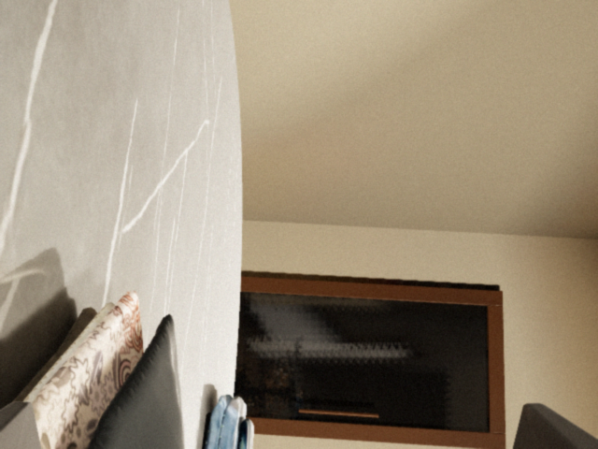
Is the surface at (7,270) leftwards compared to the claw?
yes
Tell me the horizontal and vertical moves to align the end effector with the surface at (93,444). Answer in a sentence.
Move 0.09 meters to the left and 0.16 meters down.
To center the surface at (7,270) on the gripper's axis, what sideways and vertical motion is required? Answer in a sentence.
The sideways and vertical offset from the gripper's axis to the surface at (7,270) is 0.15 meters to the left and 0.11 meters down.
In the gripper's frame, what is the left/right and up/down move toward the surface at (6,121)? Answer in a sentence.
To line the gripper up with the surface at (6,121) in its own frame, it should move 0.15 meters to the left and 0.03 meters down.
